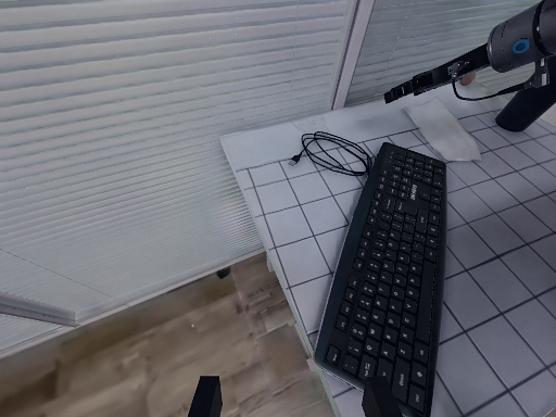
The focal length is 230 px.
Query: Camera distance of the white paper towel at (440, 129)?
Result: 21.9 inches
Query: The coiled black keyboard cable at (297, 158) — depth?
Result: 19.1 inches
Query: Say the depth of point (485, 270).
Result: 14.4 inches
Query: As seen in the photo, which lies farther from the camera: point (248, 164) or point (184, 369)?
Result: Point (184, 369)
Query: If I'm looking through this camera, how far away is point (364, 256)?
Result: 13.7 inches
